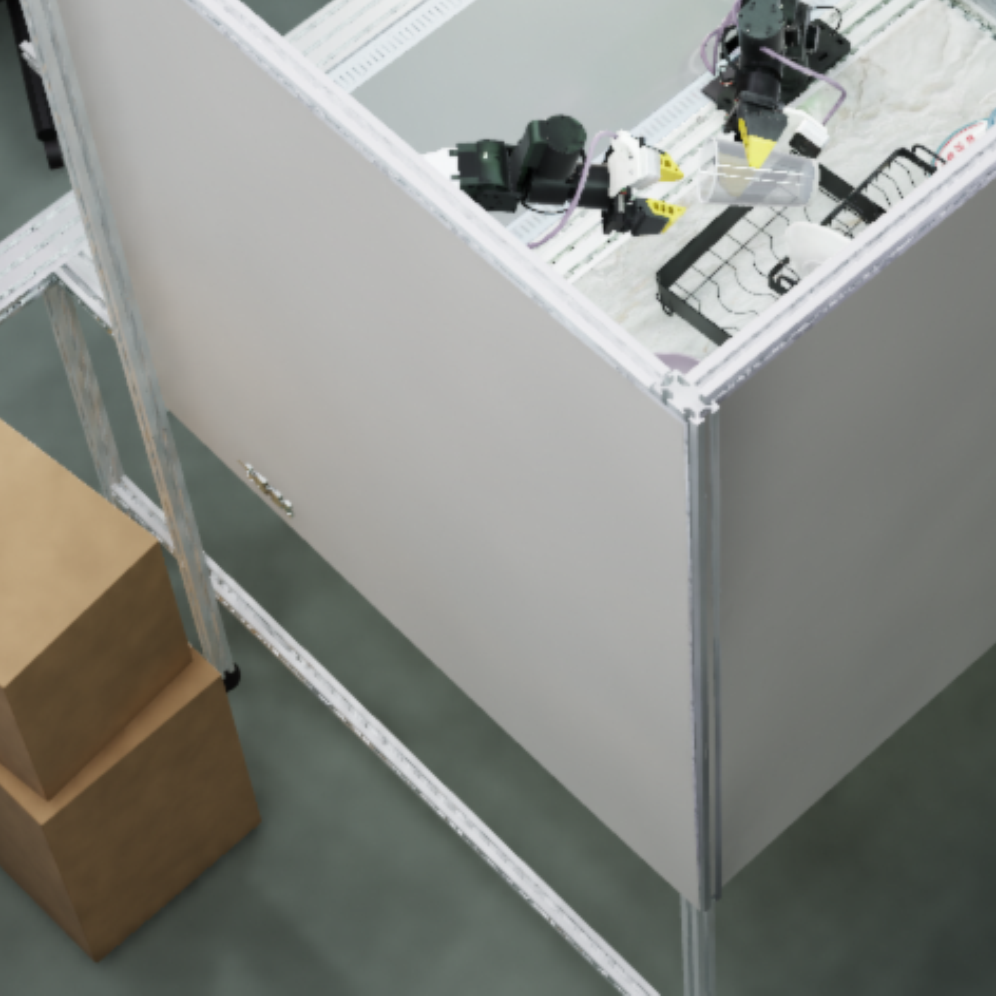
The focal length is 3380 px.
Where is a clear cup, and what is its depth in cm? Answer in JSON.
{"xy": [783, 186], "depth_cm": 422.3}
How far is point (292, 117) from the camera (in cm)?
343.2
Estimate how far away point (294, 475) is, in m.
4.222
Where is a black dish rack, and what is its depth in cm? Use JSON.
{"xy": [676, 269], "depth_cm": 442.0}
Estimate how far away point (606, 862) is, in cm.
488.5
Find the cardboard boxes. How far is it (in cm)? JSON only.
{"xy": [96, 807], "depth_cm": 454.3}
